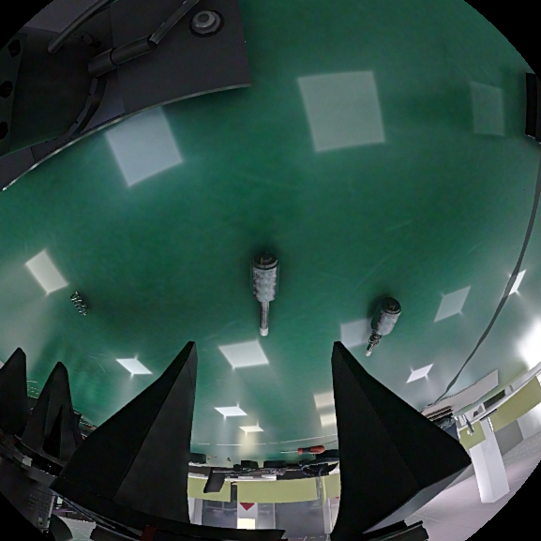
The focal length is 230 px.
Query: Which is at a greater distance from the camera, the spot at pixel (15,366) or the spot at pixel (319,359)? Return JSON.
Result: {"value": "spot at pixel (319,359)"}
Query: Give me the depth of the grey metal cylinder at (267,282). Use inches. Return JSON.
Result: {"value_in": 6.4}
Query: Looking at this photo, what's the depth of the spot at pixel (299,338) in inches? Return JSON.
Result: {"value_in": 9.4}
Query: At what distance from the camera does the spot at pixel (339,127) appear in inches? Return JSON.
Result: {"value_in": 4.7}
Query: Tell me how far into the scene the spot at pixel (191,47) sits, measured from the camera. Use inches. Return JSON.
Result: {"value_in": 2.7}
Query: Check: the spot at pixel (184,469) nearer than 2 inches to camera? Return JSON.
Result: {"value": false}
